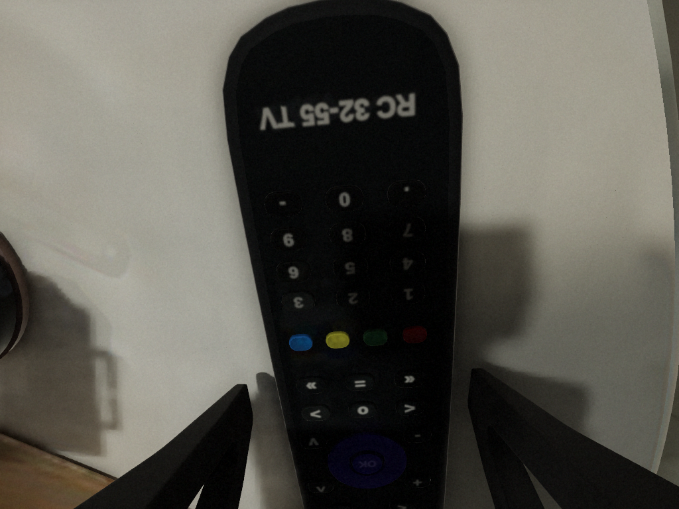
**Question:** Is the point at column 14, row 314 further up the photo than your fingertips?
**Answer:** Yep.

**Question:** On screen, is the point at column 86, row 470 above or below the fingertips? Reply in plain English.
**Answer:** In the photo, the point at column 86, row 470 is below the fingertips.

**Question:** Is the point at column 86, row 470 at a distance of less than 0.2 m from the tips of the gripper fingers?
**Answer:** Yep.

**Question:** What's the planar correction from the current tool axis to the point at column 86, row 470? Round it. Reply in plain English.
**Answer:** In the gripper frame, pointing the fingers straight at the point at column 86, row 470 calls for a shift of 0.10 m to the left and 0.05 m down.

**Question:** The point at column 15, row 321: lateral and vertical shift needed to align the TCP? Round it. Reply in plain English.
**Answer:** That's 0.10 m to the left and 0.02 m up.

